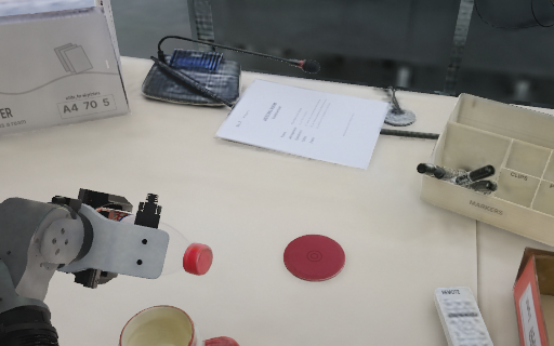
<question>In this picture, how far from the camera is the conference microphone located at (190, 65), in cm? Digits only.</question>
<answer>115.0</answer>
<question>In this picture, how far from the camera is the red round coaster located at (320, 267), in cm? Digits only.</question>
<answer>76.0</answer>
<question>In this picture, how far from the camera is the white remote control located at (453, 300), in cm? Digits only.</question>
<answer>68.7</answer>
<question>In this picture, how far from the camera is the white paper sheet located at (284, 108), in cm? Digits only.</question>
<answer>106.5</answer>
